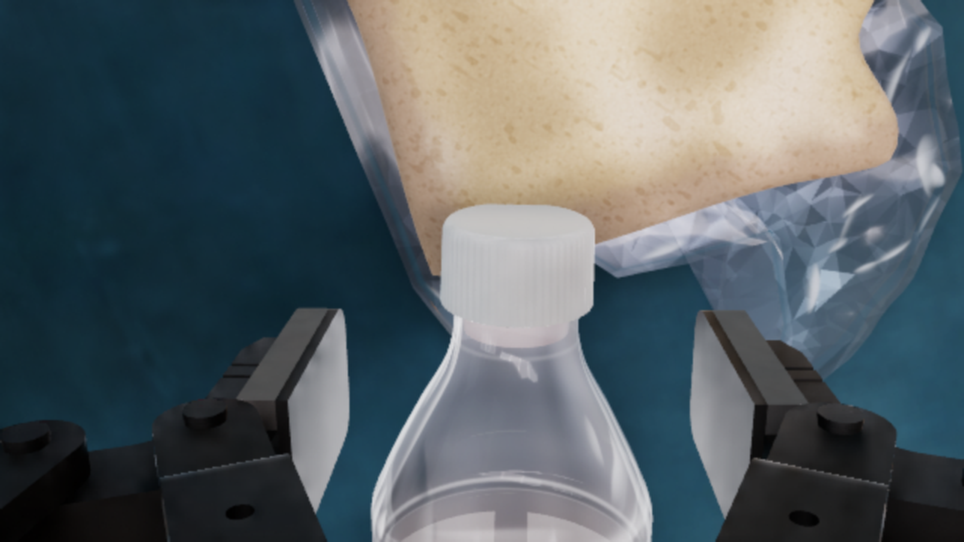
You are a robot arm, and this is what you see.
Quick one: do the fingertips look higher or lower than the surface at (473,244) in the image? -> Lower.
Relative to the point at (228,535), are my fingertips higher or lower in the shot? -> Higher.
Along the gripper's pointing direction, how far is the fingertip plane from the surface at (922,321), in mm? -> Around 78 mm.
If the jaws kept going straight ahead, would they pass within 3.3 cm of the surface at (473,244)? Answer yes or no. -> Yes.
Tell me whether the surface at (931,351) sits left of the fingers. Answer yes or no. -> No.
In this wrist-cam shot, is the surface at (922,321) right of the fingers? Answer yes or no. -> Yes.
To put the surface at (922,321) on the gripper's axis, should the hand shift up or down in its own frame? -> Down.
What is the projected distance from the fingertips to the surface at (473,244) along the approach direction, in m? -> Around 0.035 m.
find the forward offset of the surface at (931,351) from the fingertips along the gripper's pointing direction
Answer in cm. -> Around 7.8 cm.
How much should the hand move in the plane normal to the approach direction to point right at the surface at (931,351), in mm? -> Right: 100 mm, down: 27 mm.
